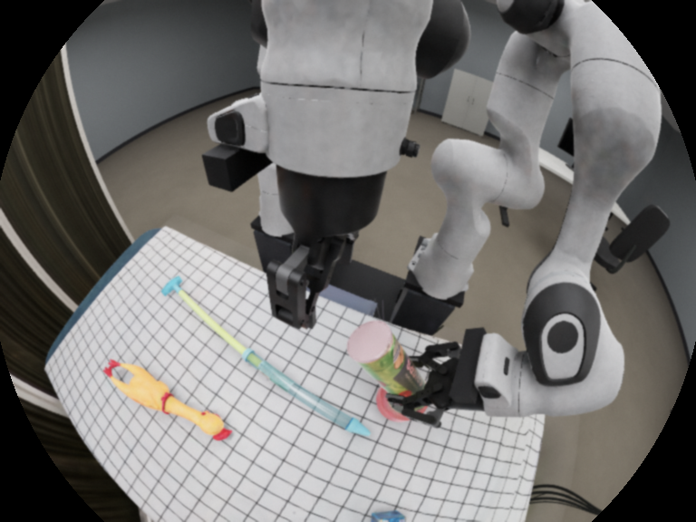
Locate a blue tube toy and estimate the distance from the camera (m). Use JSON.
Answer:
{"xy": [328, 410], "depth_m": 0.401}

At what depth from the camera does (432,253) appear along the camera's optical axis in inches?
22.67

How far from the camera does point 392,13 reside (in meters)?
0.06

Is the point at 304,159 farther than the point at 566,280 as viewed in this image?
No

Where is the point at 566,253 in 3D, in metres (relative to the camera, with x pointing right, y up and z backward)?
(0.286, 0.010, -0.232)

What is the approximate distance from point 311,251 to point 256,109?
0.321 feet

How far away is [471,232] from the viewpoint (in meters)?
0.46

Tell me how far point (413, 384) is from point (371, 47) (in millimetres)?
401

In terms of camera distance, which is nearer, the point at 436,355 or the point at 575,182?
the point at 575,182

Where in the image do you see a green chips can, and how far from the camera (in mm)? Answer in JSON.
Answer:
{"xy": [389, 376], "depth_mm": 312}

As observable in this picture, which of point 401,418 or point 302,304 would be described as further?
point 401,418

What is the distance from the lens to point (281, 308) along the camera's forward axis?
18.5 centimetres

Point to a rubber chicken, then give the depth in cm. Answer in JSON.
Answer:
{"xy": [145, 387], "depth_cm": 33.3}

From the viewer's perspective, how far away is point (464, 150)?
35.6 cm

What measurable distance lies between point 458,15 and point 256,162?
19.8 cm

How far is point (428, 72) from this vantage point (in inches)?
6.43

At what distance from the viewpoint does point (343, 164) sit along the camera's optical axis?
0.11 meters

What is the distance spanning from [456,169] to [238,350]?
21.61 inches

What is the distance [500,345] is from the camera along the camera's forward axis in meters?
0.23

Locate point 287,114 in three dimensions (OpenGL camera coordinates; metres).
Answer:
(-0.028, 0.067, -0.097)
